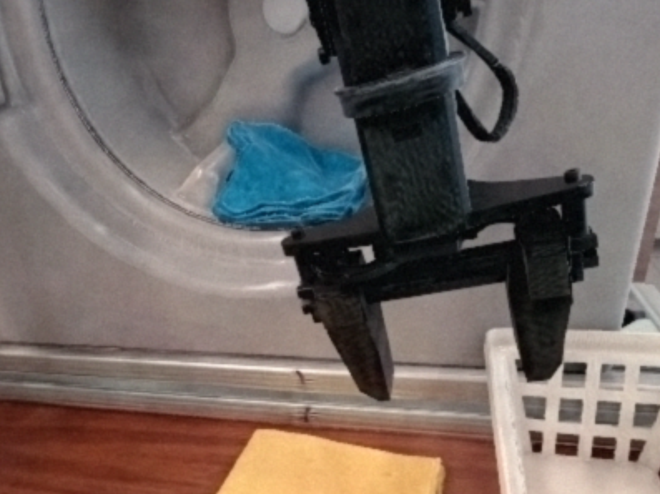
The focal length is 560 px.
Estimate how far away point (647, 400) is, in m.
0.272
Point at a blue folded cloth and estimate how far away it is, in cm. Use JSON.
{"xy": [334, 180], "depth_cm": 36.3}
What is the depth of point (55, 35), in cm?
30.6
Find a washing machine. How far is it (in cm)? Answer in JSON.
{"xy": [35, 265], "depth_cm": 32.7}
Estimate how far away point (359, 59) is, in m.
0.157
